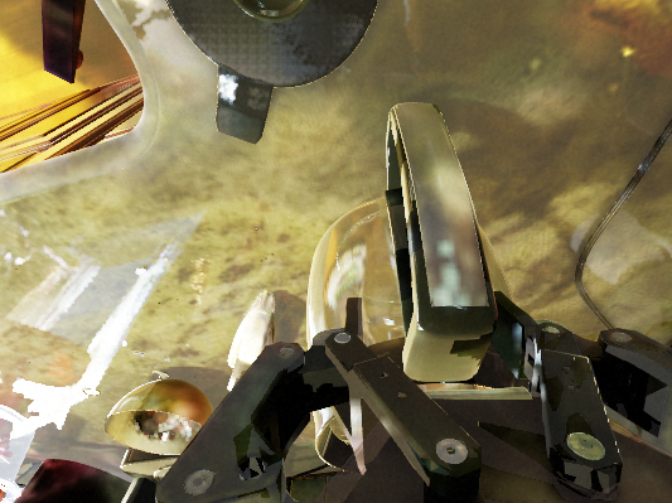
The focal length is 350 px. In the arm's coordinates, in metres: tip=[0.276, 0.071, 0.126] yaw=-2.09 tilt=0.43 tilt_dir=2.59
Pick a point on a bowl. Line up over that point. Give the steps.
Bowl: at (173, 404)
Spot straight below the gripper: (412, 272)
Error right in the image ≈ -0.239 m
Error up in the image ≈ -0.236 m
Image right, in the arm's axes = (cos(yaw), sin(yaw)) = (cos(-2.09), sin(-2.09)) = (-0.496, -0.868)
Image up, in the arm's axes = (-sin(yaw), cos(yaw)) = (0.868, -0.496)
Move = error right × image right + error up × image up = -0.239 × (-0.496, -0.868) + (-0.236) × (0.868, -0.496) = (-0.086, 0.325) m
Goal = tip + move = (0.276, 0.071) + (-0.086, 0.325) = (0.190, 0.396) m
Distance to move = √((-0.086)² + 0.325²) = 0.336 m
Lined up before moving (within 0.02 m)? 0.336 ≥ 0.02, so no
